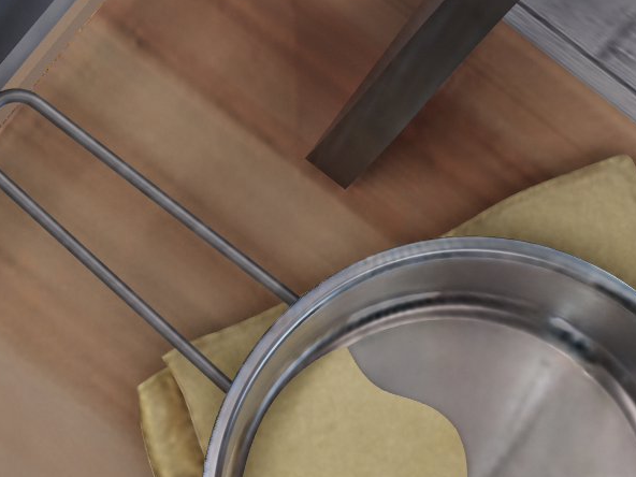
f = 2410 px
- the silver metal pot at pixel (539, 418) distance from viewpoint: 0.447 m
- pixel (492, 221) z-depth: 0.453 m
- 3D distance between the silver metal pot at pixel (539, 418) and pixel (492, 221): 0.038 m
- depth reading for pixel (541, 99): 0.464 m
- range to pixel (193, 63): 0.458 m
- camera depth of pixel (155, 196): 0.417 m
